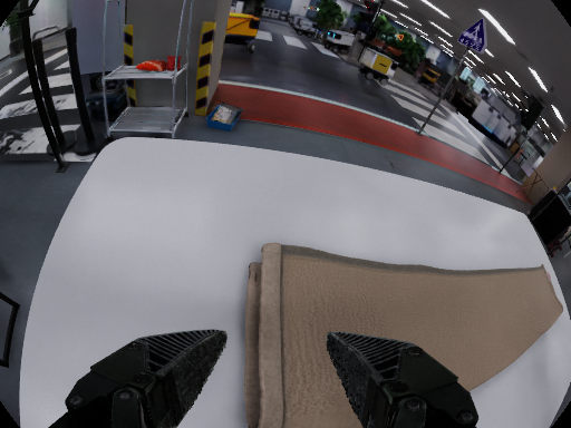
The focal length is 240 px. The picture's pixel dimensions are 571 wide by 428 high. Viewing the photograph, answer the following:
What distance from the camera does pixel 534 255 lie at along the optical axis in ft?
1.299

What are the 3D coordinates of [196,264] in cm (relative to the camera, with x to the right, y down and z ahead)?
(-7.8, 4.5, 19.5)

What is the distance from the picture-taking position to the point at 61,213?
35.87 inches

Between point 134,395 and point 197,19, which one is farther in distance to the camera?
point 197,19

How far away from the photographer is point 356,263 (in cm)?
22.9

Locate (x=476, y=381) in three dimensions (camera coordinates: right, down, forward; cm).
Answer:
(21.3, 18.7, 15.1)

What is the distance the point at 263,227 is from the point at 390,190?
0.219 meters

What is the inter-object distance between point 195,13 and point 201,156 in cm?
161.1

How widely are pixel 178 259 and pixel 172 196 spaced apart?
0.246 ft

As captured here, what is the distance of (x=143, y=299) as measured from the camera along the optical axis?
0.529 ft

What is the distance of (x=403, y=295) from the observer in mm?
216

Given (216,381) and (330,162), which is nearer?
(216,381)

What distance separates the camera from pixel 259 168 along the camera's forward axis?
29.1 cm

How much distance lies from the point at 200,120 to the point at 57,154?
114.6 centimetres

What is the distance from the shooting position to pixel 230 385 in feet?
0.460

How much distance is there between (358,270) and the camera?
0.735 ft

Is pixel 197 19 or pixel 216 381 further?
pixel 197 19
